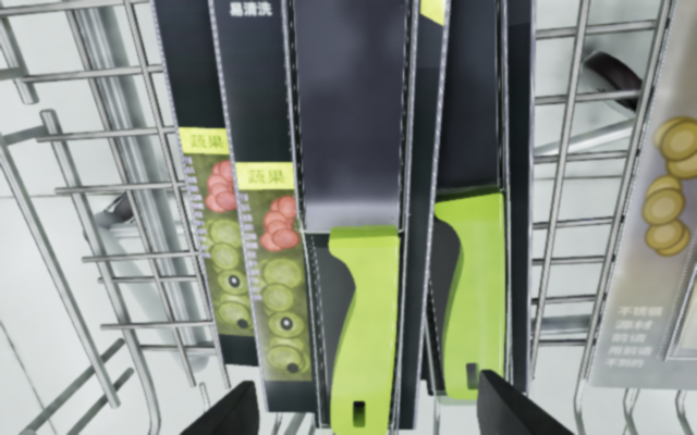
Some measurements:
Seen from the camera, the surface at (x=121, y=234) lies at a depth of 558 millimetres.
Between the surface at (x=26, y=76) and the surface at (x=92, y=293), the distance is 686 millimetres.
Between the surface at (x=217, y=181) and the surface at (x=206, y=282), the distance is 57 millimetres.
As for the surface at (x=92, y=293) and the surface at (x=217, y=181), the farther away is the surface at (x=92, y=293).
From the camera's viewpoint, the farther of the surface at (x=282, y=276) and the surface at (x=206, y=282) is the surface at (x=206, y=282).
